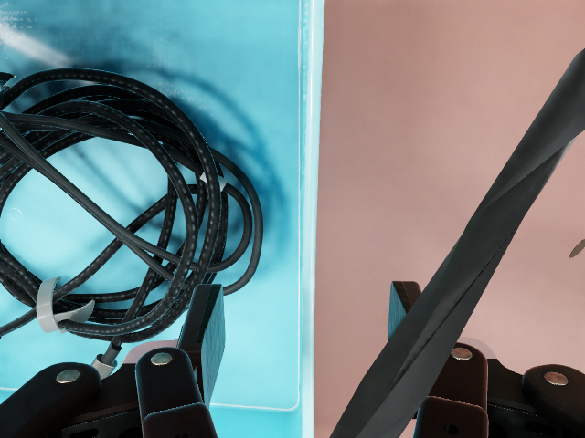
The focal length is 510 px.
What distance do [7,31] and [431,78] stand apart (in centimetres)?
19.3

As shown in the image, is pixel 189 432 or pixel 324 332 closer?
pixel 189 432

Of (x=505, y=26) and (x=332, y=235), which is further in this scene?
(x=332, y=235)

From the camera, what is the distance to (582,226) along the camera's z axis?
0.772 feet

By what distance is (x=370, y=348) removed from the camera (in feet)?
0.879

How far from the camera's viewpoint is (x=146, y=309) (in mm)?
257

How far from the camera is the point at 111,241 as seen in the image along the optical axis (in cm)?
24.9

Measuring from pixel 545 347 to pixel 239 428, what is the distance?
162 mm

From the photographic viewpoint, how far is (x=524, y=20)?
0.694ft

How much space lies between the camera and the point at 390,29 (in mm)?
219

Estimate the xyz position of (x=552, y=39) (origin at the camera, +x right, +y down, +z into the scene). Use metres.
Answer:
(0.108, -0.075, 0.213)

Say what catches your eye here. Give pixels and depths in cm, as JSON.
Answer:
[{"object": "black cable", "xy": [52, 124], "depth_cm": 21.2}]

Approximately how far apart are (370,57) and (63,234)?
175mm

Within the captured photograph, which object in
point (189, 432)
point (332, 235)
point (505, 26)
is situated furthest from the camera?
point (332, 235)

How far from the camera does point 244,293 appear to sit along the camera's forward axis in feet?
0.858

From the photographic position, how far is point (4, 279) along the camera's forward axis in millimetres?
261

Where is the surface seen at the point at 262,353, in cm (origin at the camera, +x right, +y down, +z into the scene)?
(-1.6, 7.2, 27.2)

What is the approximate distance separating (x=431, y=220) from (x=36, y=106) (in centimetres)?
19.3
